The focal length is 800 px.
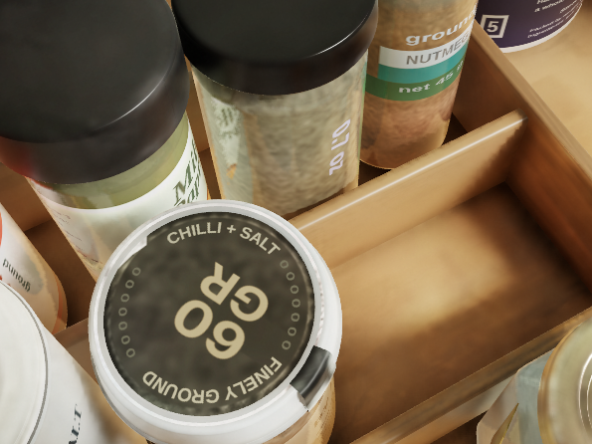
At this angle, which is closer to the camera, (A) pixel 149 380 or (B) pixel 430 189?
(A) pixel 149 380

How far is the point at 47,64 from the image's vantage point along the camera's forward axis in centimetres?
17.3

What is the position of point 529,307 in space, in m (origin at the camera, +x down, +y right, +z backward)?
(0.028, 0.077, -0.259)

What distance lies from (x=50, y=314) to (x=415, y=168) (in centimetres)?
11.9

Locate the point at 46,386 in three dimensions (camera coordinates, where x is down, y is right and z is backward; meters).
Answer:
(0.029, -0.044, -0.144)

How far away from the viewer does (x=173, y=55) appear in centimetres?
17.3

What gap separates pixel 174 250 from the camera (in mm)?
177

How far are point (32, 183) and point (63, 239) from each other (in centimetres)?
8.2

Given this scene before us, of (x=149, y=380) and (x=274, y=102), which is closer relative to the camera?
(x=149, y=380)

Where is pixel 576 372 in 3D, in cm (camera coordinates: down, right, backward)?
(3.2, 6.0, -16.8)

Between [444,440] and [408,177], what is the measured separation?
8.0cm

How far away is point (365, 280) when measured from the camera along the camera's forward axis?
0.870ft

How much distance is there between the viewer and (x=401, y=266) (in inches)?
10.52

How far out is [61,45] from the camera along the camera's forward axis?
17.5 cm

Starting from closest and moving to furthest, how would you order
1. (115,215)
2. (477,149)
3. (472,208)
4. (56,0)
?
(56,0) < (115,215) < (477,149) < (472,208)

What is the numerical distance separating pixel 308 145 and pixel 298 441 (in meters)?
0.076

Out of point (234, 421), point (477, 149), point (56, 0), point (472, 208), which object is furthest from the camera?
point (472, 208)

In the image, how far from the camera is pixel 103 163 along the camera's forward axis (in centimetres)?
17.5

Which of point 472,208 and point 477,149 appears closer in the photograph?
point 477,149

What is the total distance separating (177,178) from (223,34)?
43 mm

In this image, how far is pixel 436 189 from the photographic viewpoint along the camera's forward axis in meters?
0.256

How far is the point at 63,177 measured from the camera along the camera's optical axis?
17.8cm

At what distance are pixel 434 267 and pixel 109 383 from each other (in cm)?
13.4
